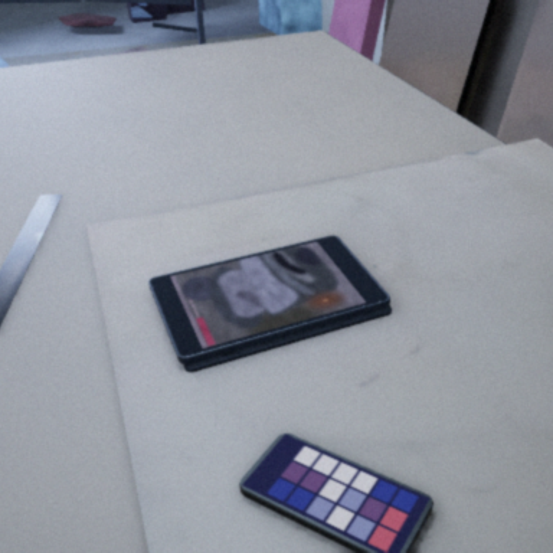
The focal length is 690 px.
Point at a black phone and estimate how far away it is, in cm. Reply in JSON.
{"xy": [329, 501], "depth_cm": 58.8}
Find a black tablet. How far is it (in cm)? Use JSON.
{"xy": [271, 285], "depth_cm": 83.9}
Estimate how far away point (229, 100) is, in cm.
140.7
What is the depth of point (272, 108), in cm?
137.2
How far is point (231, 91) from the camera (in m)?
1.45
